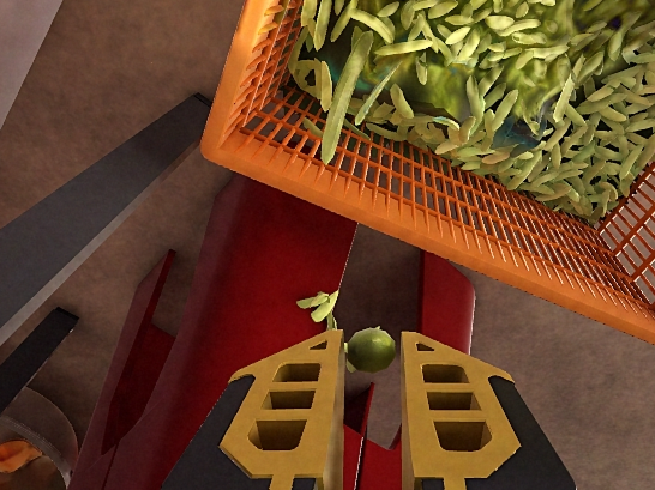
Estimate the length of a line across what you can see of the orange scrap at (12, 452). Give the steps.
Physical size ≈ 5.6 cm
Endpoints: (6, 441), (20, 465)
Size in the image = √((20 - 6)² + (465 - 441)²) = 28 px
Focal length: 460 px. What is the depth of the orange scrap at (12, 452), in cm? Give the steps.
Distance = focal length × physical size / size in the image = 460 × 5.6 / 28 = 92.0 cm
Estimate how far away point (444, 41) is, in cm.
42.3
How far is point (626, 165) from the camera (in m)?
0.563
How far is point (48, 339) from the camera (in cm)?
70.5
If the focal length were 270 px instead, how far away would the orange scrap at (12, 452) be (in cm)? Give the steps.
Distance = focal length × physical size / size in the image = 270 × 5.6 / 28 = 54.0 cm
